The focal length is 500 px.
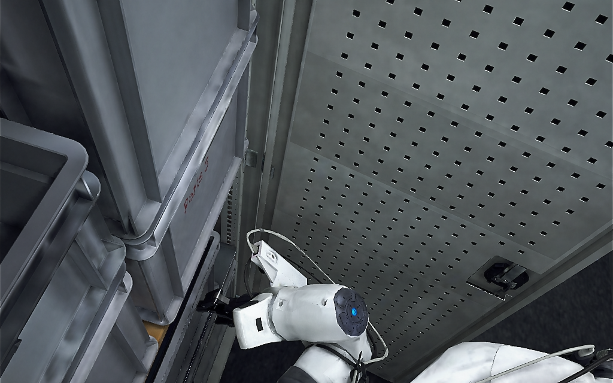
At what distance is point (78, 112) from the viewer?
37.5 centimetres

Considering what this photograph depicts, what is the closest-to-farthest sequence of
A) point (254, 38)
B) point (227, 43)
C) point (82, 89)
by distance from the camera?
1. point (82, 89)
2. point (227, 43)
3. point (254, 38)

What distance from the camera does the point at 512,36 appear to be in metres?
0.605

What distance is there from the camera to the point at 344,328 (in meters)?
0.713

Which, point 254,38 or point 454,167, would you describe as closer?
point 254,38

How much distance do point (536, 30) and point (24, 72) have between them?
0.537 meters

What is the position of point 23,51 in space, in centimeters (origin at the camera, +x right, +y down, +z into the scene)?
(-18.9, -9.3, 33.3)

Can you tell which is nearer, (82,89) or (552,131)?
(82,89)

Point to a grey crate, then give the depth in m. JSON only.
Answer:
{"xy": [187, 221], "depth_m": 0.731}

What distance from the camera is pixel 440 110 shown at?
0.740 m

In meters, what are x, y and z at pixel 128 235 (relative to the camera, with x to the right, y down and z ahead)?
(-0.184, 0.046, 0.515)

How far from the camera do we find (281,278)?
871 millimetres

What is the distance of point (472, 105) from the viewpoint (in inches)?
27.92

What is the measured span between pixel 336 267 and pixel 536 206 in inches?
22.84

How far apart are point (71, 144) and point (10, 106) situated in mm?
66

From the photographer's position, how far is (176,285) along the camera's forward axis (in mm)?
758

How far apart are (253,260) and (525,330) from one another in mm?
1613

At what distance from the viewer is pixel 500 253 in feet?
3.109
